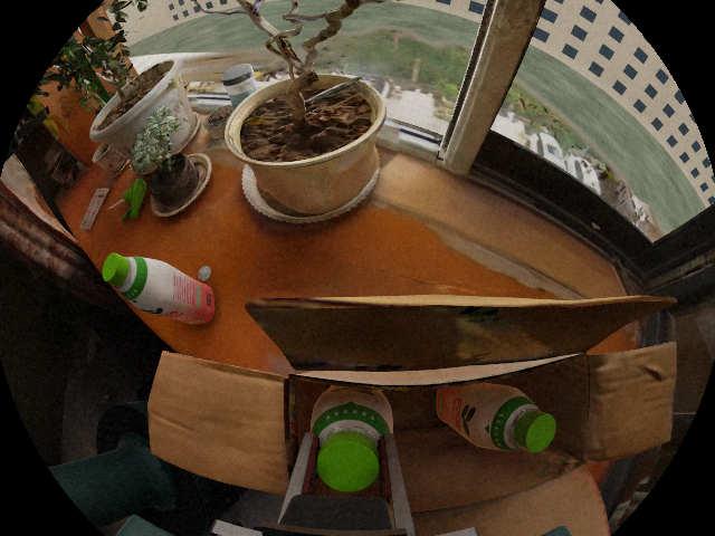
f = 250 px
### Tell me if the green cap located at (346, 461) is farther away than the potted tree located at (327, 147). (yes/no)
no

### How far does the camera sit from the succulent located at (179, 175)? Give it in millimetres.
359 mm

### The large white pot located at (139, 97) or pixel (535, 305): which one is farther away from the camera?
the large white pot located at (139, 97)

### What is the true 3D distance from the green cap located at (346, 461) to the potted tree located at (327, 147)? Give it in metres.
0.304 m

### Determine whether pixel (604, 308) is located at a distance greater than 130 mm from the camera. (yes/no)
no

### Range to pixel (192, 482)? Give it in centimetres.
36.7 cm

